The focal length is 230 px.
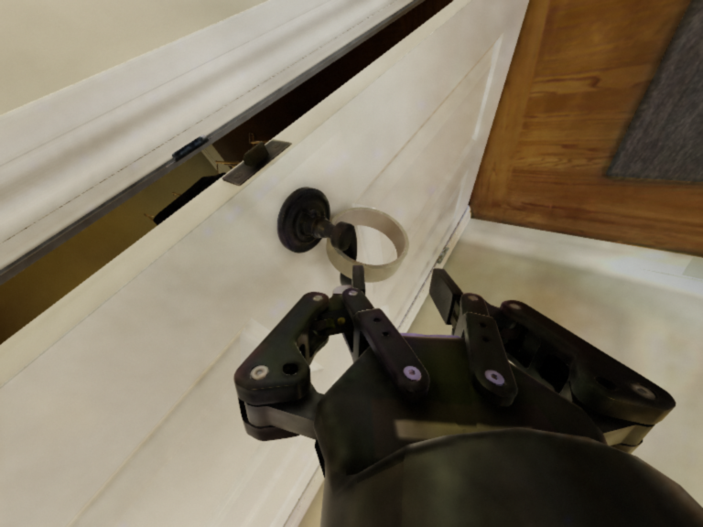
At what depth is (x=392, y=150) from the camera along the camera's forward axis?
0.314 meters

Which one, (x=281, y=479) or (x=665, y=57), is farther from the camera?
(x=665, y=57)

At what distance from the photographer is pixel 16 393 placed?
11.1cm

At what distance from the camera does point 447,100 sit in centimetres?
43.2

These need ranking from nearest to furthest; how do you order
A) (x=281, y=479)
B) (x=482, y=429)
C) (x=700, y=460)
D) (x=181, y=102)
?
(x=482, y=429)
(x=181, y=102)
(x=281, y=479)
(x=700, y=460)

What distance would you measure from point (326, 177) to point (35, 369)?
223 millimetres

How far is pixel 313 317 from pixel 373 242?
0.305 m

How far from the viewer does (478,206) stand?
114.7cm

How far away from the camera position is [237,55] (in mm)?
230

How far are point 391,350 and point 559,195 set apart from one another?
119.1 centimetres

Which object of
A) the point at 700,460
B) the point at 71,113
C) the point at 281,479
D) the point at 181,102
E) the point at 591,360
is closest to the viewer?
the point at 591,360

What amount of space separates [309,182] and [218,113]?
0.422 feet

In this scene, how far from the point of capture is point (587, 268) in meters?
0.889

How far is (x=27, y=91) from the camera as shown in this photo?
15.7 cm

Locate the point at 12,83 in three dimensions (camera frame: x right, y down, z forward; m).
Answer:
(-0.225, -0.119, 0.152)

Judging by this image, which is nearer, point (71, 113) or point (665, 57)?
point (71, 113)

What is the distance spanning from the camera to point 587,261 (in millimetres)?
906

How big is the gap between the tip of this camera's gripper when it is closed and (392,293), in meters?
0.473

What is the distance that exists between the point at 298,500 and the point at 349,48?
1.110 m

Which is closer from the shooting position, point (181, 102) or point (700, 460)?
point (181, 102)

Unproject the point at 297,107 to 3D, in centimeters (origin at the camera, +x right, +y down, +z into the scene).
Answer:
(-32.1, -91.9, 134.8)

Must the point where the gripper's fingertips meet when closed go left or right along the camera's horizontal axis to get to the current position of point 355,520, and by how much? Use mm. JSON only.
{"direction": "left", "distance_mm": 33}

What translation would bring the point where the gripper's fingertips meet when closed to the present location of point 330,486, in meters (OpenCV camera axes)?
(-0.038, 0.038, -0.121)

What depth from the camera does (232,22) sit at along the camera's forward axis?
0.218 m

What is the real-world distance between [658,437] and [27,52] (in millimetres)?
1240

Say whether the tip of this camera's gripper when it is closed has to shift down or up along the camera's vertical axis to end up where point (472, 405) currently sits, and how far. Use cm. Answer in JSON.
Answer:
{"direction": "down", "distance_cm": 3.1}

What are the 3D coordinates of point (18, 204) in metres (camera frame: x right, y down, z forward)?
(-0.236, -0.042, 0.163)
